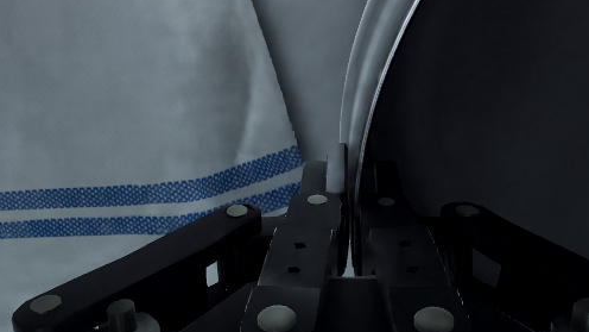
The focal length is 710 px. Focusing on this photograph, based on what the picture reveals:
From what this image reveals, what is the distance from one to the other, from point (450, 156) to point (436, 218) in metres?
0.110

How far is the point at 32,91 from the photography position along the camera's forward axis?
28.6cm

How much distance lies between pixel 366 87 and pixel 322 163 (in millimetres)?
39

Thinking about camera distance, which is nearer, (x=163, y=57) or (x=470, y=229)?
(x=470, y=229)

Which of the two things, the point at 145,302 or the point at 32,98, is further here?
the point at 32,98

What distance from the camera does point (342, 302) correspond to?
0.133m

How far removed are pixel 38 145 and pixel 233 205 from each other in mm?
156

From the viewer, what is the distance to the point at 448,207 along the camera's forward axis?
16.4 cm

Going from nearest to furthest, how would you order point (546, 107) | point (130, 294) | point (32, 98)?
1. point (130, 294)
2. point (546, 107)
3. point (32, 98)

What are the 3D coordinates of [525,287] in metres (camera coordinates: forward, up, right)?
(0.144, -0.025, 0.047)

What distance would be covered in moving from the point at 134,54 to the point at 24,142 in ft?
0.199

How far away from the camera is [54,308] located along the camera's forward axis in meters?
0.132

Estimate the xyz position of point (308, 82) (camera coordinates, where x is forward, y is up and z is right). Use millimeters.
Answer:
(281, 33, 5)

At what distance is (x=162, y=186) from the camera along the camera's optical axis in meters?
0.301

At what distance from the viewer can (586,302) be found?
130 millimetres

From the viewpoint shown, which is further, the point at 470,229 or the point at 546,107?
the point at 546,107

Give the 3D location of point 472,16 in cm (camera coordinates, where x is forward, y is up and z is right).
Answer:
(25.4, 5.5, 6.5)

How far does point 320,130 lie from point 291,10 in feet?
0.165

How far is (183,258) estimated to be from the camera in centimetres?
14.8

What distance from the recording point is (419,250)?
0.451ft

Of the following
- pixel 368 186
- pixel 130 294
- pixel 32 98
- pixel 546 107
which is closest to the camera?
pixel 130 294

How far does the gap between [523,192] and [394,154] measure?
56mm

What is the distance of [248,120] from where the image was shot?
0.285m
